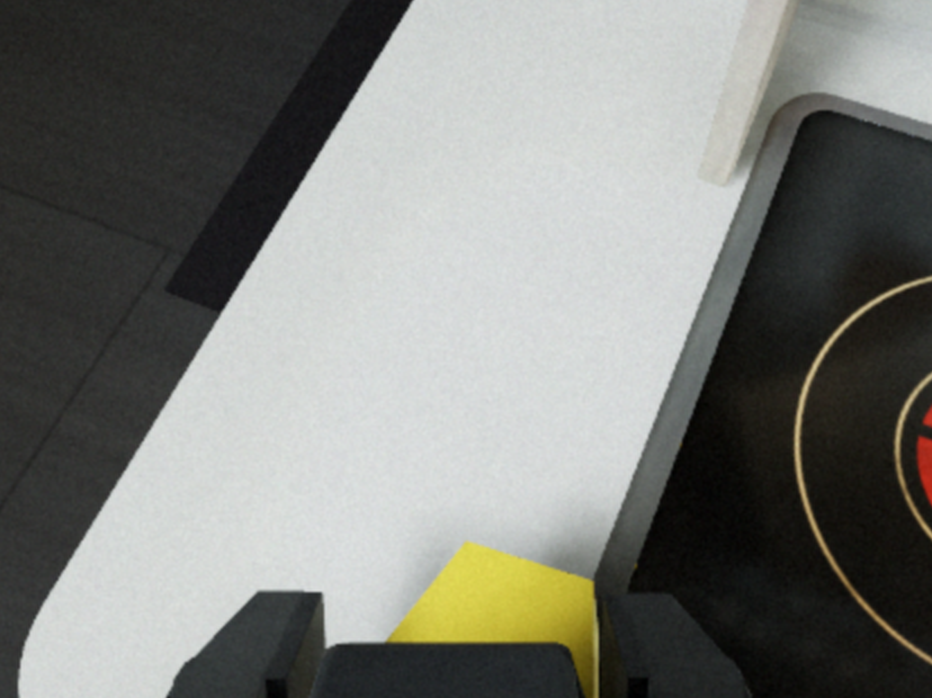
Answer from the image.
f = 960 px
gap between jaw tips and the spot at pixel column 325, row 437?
Roughly 7.3 centimetres.

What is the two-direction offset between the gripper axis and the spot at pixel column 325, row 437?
3.5 centimetres to the left, 2.0 centimetres up.

